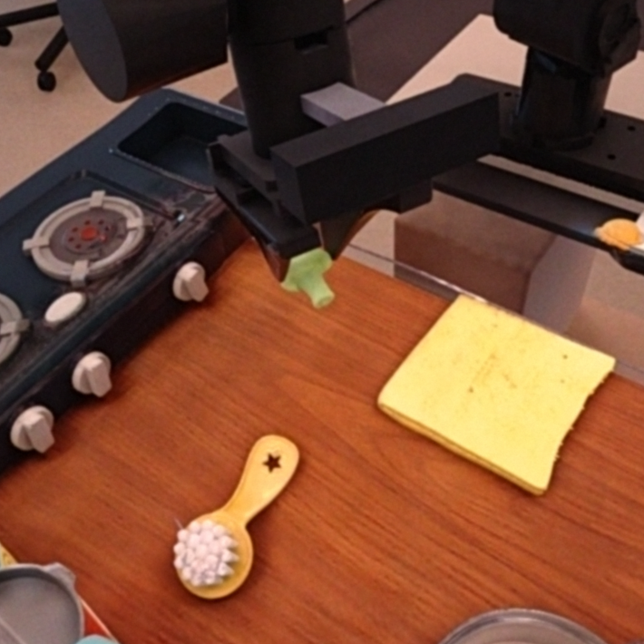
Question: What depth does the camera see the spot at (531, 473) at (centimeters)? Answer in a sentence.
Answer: Its depth is about 40.0cm.

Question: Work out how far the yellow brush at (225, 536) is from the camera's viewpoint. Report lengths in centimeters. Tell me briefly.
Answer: 36.5cm, roughly.

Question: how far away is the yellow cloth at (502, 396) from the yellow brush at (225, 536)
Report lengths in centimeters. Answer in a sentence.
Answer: It's about 17.9cm.

